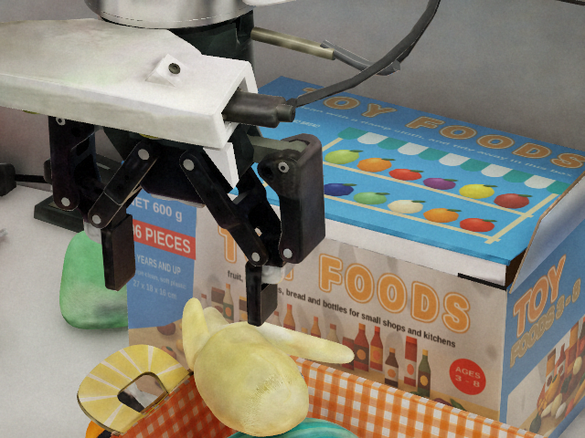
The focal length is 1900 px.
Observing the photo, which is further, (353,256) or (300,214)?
(353,256)

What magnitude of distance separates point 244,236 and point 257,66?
54.8 cm

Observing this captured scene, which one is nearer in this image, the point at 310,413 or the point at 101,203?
the point at 101,203

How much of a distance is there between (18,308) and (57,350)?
0.229ft

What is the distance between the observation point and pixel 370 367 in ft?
3.92

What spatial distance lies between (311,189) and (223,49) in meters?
0.08

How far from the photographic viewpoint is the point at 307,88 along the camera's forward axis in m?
1.37

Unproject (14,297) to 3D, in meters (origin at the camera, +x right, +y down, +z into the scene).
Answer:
(-0.210, 0.060, 1.433)

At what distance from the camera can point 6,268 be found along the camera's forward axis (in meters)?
1.47

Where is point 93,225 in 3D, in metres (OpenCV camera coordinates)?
(-0.103, 0.004, 0.980)

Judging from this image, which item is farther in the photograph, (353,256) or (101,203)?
(353,256)

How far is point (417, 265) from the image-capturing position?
114.4 centimetres

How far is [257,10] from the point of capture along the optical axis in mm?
1450

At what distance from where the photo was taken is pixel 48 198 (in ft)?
5.10

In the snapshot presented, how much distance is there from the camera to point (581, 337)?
125.6cm

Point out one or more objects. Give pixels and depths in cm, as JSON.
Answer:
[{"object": "banana plush toy", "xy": [255, 370], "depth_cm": 107.3}]

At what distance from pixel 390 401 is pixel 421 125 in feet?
0.83

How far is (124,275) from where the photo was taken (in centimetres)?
100.4
